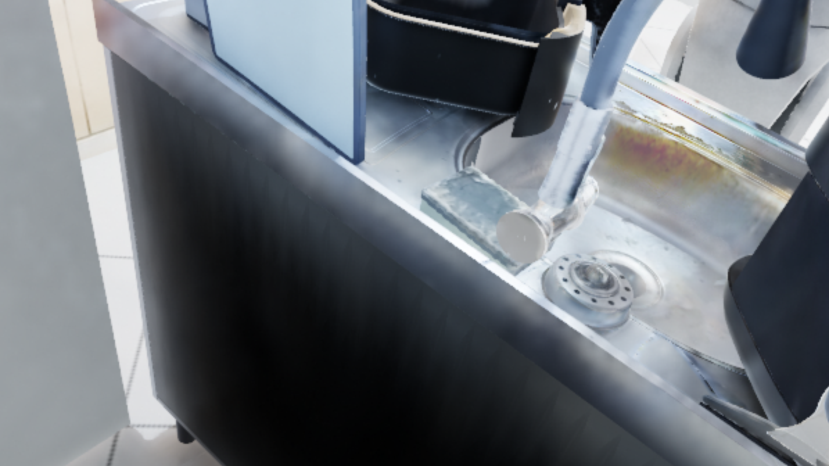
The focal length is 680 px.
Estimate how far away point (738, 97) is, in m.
0.976
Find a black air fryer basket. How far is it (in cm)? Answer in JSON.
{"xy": [412, 57], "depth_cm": 72.3}
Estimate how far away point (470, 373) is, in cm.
61.1
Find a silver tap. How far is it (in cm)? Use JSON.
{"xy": [534, 223], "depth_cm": 44.6}
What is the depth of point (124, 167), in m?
0.876
